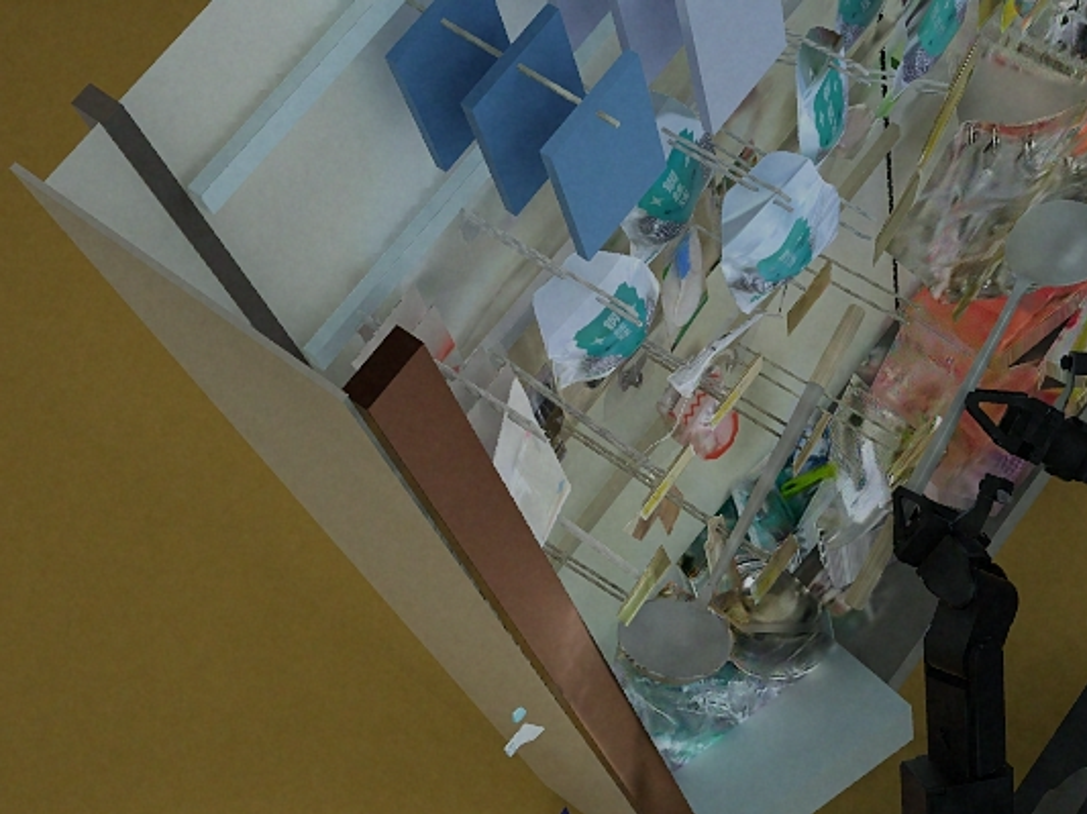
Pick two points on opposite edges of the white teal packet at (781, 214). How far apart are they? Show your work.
Actual size ~ 12.6 cm
Edge pixels: (722, 270), (821, 178)
Apparent size = sqrt((821 - 722)**2 + (270 - 178)**2) = 135 px
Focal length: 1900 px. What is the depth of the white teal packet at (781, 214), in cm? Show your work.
Distance = focal length * actual size / apparent size = 1900 * 12.6 / 135 = 177.3 cm
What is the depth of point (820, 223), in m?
1.822
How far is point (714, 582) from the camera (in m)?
2.114
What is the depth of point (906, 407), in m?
3.119
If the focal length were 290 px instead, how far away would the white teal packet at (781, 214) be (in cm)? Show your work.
Distance = focal length * actual size / apparent size = 290 * 12.6 / 135 = 27.1 cm
